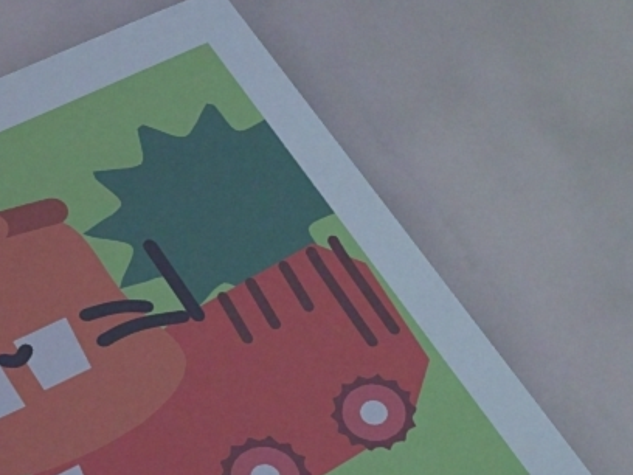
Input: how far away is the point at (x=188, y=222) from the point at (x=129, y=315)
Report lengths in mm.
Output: Approx. 16 millimeters.
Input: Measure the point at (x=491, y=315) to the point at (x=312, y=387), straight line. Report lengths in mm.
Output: Approx. 26 millimeters.
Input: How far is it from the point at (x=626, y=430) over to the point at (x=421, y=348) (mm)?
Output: Approx. 27 millimeters.
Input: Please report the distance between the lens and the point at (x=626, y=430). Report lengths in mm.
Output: Approx. 459 millimeters.
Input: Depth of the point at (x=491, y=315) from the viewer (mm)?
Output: Approx. 469 millimeters.
